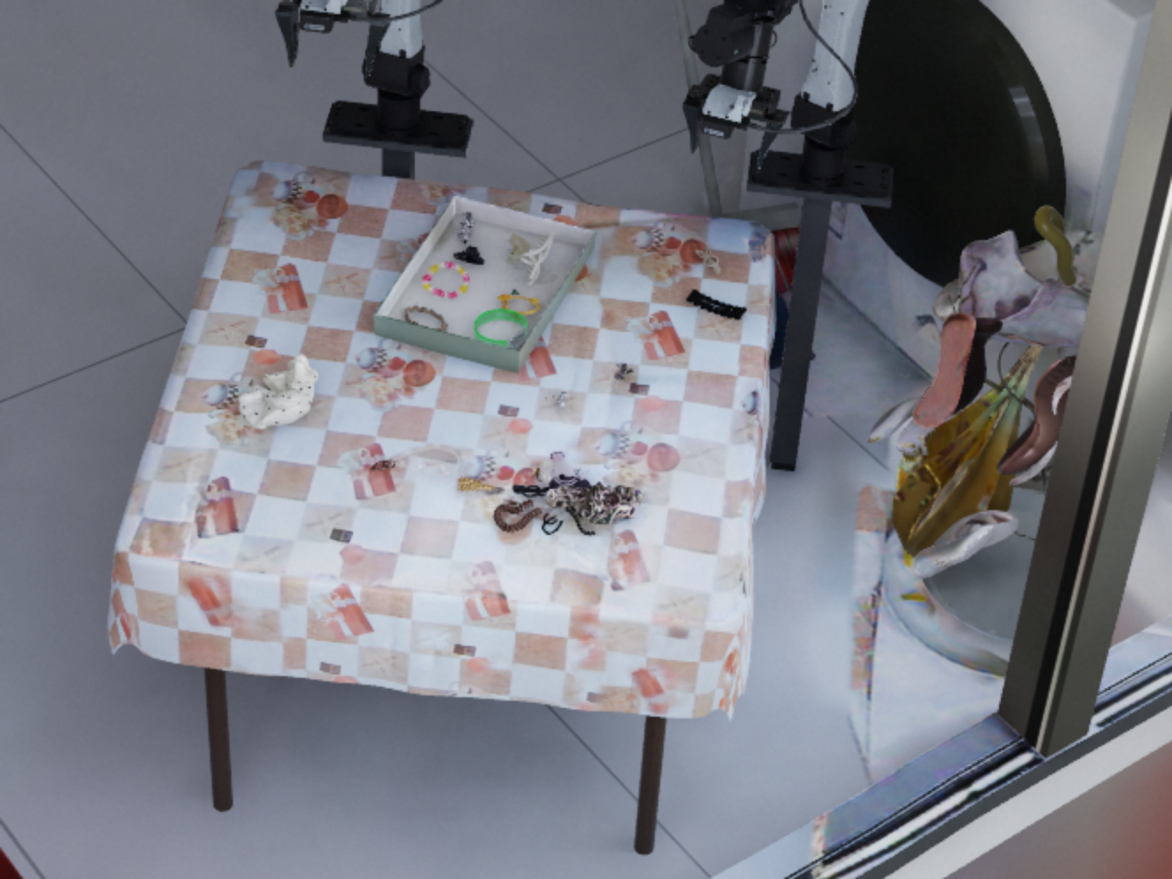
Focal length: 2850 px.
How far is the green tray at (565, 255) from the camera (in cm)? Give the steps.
Real size ≈ 22.0 cm
Edges: (409, 263), (561, 304)
Apparent size = sqrt((561 - 409)^2 + (304 - 263)^2) = 157 px
Depth = focal length * real size / apparent size = 2850 * 22.0 / 157 = 399.4 cm
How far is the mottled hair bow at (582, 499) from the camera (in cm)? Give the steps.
Real size ≈ 11.7 cm
Edges: (545, 494), (635, 508)
Apparent size = sqrt((635 - 545)^2 + (508 - 494)^2) = 91 px
Depth = focal length * real size / apparent size = 2850 * 11.7 / 91 = 366.4 cm
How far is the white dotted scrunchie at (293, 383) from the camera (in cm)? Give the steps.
Real size ≈ 11.5 cm
Edges: (244, 419), (317, 375)
Apparent size = sqrt((317 - 244)^2 + (419 - 375)^2) = 85 px
Depth = focal length * real size / apparent size = 2850 * 11.5 / 85 = 385.6 cm
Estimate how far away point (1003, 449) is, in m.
4.14
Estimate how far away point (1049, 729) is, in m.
3.83
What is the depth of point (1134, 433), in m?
3.47
